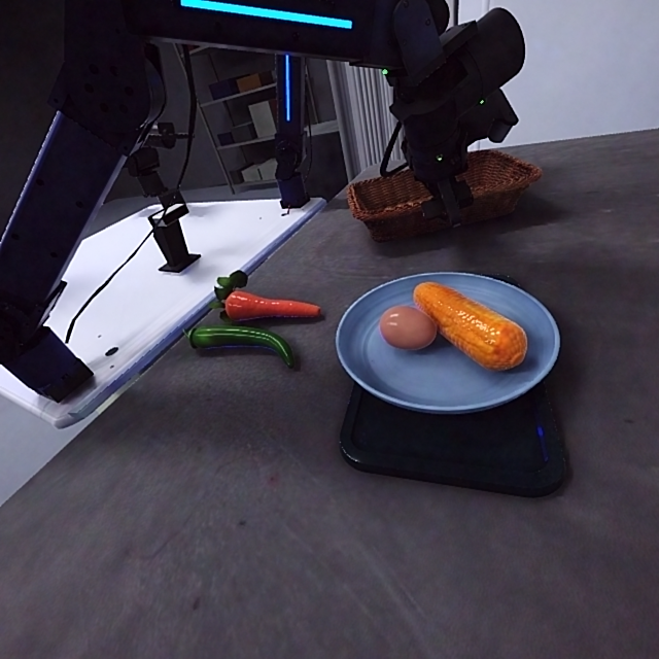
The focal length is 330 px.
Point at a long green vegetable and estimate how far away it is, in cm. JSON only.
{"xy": [244, 335], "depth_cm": 40.3}
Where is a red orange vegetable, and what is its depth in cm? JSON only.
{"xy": [255, 306], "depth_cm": 44.0}
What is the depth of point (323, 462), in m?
0.273
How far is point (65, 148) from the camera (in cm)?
27.6
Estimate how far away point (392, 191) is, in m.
0.652
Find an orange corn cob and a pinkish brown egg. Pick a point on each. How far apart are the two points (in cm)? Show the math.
Orange corn cob: pixel (476, 335), depth ≈ 27.9 cm
Pinkish brown egg: pixel (408, 323), depth ≈ 30.8 cm
Offset across the image ≈ 5.1 cm
Depth offset = 30.8 - 27.9 = 2.9 cm
Straight-line distance = √(offset across the image² + depth offset²) = √(5.1² + 2.9²) = 5.9 cm
